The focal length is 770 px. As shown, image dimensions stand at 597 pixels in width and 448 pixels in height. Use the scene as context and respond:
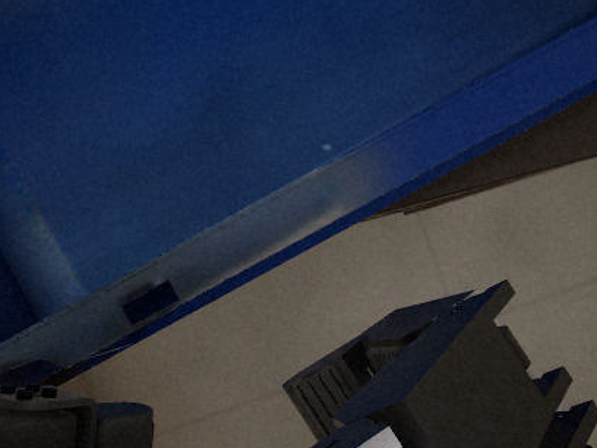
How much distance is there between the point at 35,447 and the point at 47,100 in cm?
25.8

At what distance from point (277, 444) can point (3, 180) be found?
89.7 centimetres

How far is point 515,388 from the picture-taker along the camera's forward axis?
14.1 centimetres

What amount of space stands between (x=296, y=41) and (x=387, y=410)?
1.026ft

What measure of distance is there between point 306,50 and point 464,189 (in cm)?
11.3

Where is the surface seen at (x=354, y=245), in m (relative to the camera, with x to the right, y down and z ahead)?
(0.089, 0.034, 1.223)

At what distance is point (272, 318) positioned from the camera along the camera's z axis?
1210mm

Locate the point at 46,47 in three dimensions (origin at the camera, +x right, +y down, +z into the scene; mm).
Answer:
(-132, -92, 400)

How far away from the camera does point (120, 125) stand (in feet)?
1.305

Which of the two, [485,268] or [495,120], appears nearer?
[495,120]

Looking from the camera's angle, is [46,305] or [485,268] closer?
[46,305]

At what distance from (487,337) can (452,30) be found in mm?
294

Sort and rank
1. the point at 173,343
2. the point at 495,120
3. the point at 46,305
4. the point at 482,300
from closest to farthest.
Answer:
the point at 482,300 → the point at 495,120 → the point at 46,305 → the point at 173,343

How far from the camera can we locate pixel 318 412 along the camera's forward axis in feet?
0.679

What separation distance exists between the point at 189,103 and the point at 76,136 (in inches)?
2.42

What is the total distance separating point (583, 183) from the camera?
49.18 inches

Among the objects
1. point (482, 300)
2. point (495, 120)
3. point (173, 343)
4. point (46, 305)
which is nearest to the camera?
point (482, 300)

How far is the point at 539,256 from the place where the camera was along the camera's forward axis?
123.9 centimetres

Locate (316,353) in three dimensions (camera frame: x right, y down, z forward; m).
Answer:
(0.029, 0.206, 1.211)

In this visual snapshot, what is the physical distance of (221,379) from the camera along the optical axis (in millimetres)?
1200

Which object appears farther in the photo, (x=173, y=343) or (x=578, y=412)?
(x=173, y=343)

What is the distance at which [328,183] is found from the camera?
11.30 inches

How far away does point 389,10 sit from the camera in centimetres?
40.8
